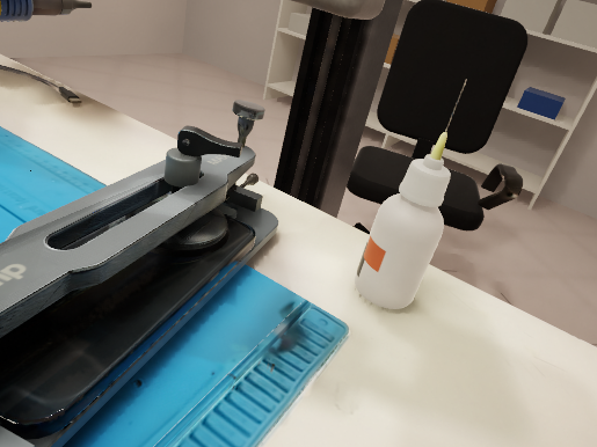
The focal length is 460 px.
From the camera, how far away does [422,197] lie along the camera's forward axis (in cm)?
22.4

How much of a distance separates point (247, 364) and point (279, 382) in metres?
0.016

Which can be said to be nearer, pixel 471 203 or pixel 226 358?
pixel 226 358

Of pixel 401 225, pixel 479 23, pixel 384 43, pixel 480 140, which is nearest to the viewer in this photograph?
pixel 401 225

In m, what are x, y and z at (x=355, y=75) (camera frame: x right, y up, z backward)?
(0.086, 0.223, -0.689)

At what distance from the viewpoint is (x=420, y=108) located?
168.7 cm

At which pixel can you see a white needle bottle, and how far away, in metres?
[392,248], 0.233 metres

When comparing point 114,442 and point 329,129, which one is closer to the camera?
point 114,442

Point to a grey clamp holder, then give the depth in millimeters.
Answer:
[183, 225], 209 millimeters

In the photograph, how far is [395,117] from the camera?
1717 millimetres

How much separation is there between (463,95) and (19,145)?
5.229 feet

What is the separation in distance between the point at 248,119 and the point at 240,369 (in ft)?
0.484

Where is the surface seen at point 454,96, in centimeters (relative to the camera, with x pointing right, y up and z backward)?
(56.9, 46.1, -164.8)

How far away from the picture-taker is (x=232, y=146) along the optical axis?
0.218 metres

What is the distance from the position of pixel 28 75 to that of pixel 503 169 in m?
1.335

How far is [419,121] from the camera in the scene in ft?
5.584

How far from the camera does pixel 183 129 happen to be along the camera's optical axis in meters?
0.216

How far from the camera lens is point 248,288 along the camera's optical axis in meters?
0.239

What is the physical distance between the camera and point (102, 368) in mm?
156
